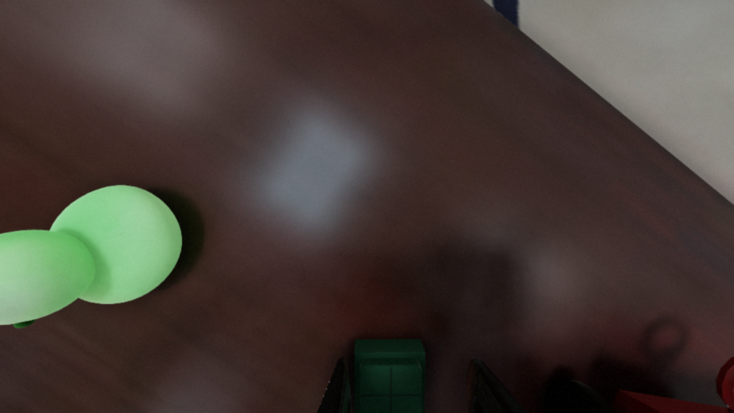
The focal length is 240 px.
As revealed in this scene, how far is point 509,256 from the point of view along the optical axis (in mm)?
113

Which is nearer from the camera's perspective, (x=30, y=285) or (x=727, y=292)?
(x=30, y=285)

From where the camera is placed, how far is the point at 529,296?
114mm

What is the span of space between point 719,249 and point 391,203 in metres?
0.157

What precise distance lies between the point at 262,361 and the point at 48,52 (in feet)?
0.546

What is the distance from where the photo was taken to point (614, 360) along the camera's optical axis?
0.117 meters

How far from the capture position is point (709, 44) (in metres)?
0.074

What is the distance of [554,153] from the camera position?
4.30 inches

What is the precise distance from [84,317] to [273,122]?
128 mm

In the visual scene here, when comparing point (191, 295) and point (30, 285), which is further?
point (191, 295)

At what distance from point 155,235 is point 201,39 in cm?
8.5

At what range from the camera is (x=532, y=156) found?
0.109m

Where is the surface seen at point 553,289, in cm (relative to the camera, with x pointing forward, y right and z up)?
(11.4, 8.9, -3.9)

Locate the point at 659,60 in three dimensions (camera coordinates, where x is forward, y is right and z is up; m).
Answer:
(0.086, 0.105, 0.053)

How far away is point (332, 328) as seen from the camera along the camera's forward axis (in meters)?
0.114

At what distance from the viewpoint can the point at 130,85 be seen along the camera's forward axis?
105 mm

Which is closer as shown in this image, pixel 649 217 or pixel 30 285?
pixel 30 285
